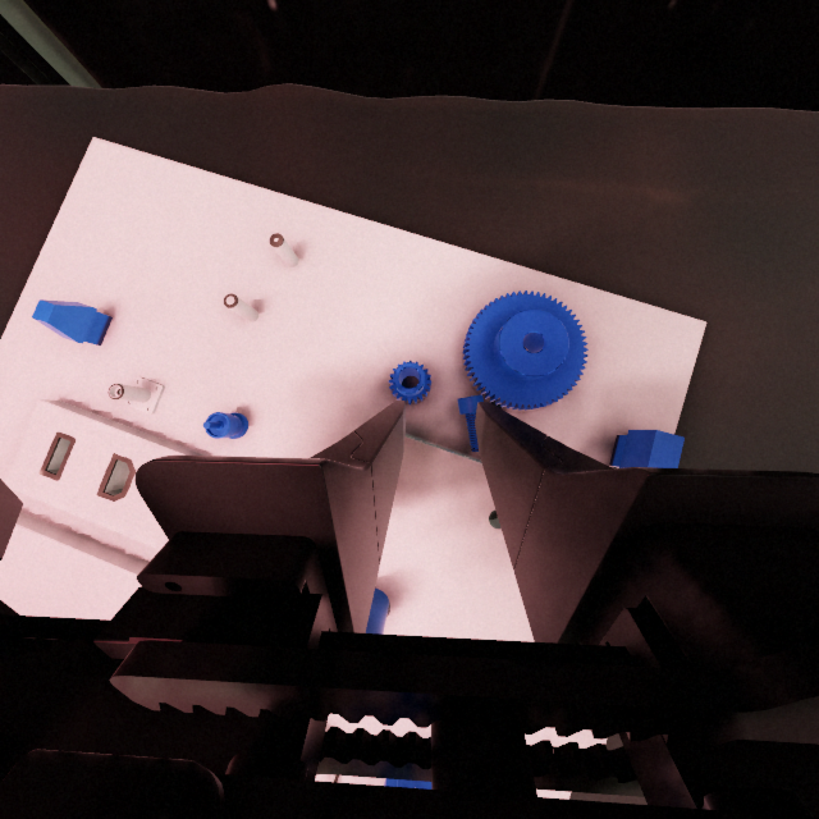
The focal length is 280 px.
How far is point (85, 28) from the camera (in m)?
0.42
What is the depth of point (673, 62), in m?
0.48
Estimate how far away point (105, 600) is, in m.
0.14
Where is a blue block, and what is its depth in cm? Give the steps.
Location: (78, 319)
Edge pixels: (65, 338), (77, 302)
Apparent span = sqrt((77 - 65)^2 + (338 - 302)^2) = 38 px
Physical span: about 2.0 cm
Depth = focal length * physical span / apparent span = 280 * 2.0 / 38 = 14.7 cm
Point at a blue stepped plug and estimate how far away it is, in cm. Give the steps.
Location: (233, 420)
Edge pixels: (203, 425), (247, 425)
Apparent span = 247 - 203 = 44 px
Physical span: about 2.1 cm
Depth = focal length * physical span / apparent span = 280 * 2.1 / 44 = 13.4 cm
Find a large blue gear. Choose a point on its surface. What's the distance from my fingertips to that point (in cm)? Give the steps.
Where the fingertips would meet: pixel (441, 413), depth: about 11.3 cm
Large blue gear: pixel (550, 360), depth: about 13.3 cm
Ahead = object depth - fingertip depth = 13.3 - 11.3 = 2.0 cm
Right of the fingertips: about 5.5 cm
Down from the fingertips: about -2.5 cm
Straight-line distance = sqrt(ahead^2 + right^2 + down^2) = sqrt(2.0^2 + 5.5^2 + (-2.5)^2) = 6.4 cm
